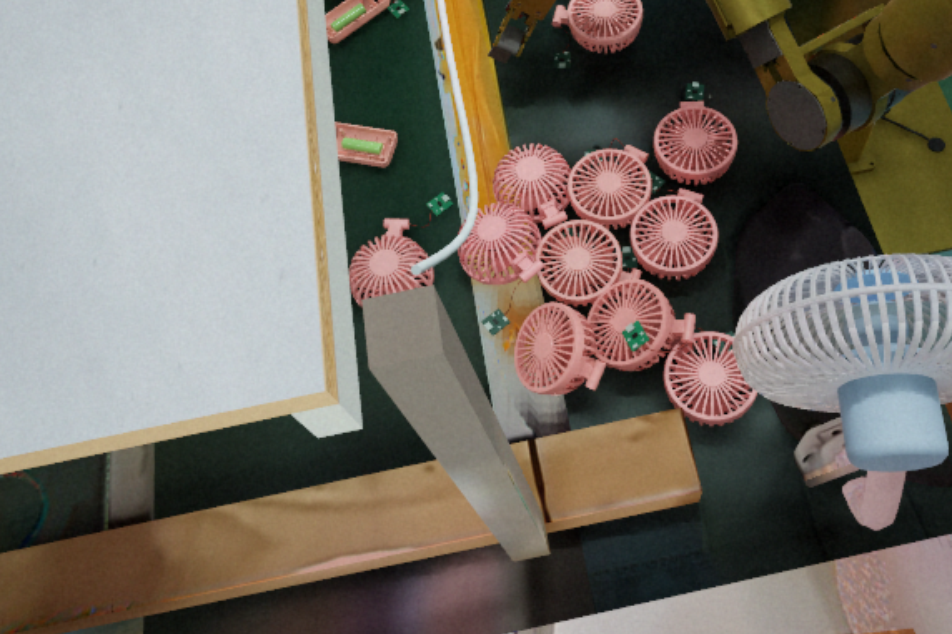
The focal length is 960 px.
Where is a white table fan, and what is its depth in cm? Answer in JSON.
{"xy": [901, 345], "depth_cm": 65.9}
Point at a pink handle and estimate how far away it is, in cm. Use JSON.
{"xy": [361, 12], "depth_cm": 125.1}
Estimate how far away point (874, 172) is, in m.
1.608
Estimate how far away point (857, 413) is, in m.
0.706
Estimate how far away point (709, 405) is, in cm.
94.1
